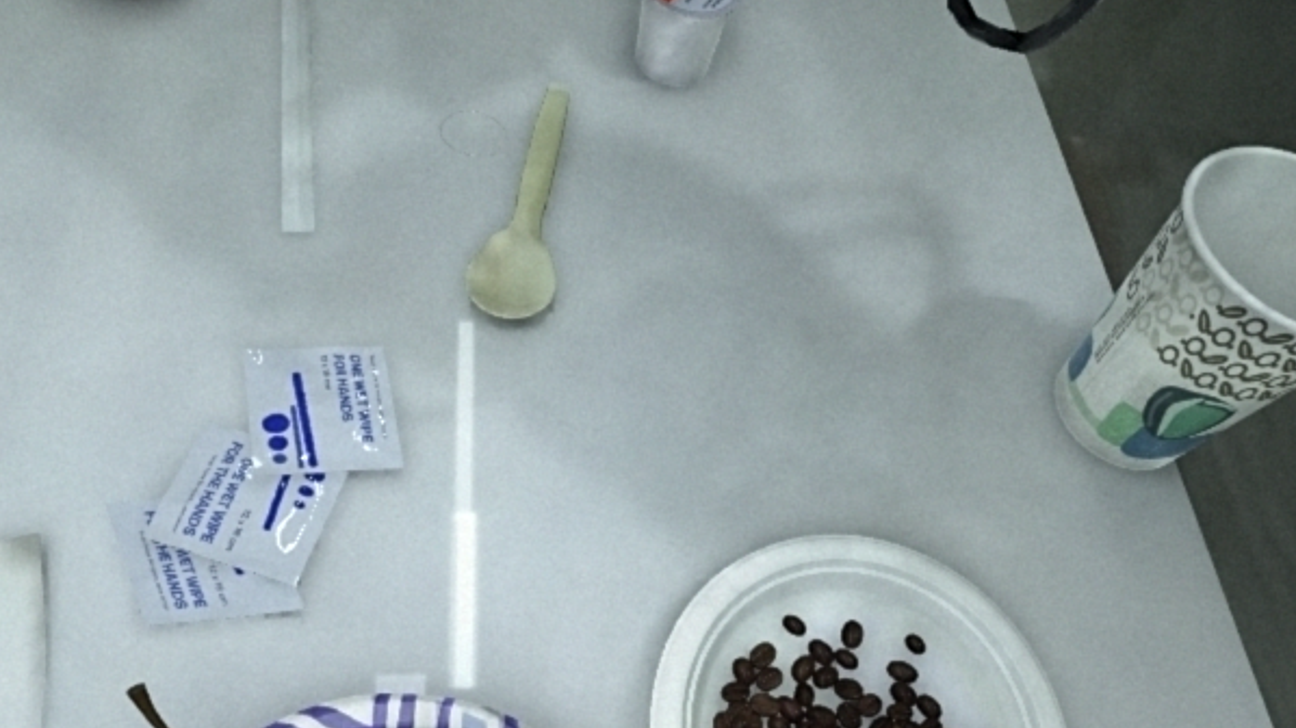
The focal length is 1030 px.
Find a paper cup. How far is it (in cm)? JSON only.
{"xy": [1180, 323], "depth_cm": 37.0}
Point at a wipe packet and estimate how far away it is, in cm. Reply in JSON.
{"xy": [269, 516], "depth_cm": 36.3}
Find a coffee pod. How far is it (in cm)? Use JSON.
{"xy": [694, 11], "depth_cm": 47.1}
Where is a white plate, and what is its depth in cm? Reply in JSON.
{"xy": [880, 577], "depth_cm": 38.4}
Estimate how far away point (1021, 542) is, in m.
0.415
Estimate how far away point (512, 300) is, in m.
0.429
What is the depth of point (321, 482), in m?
0.375
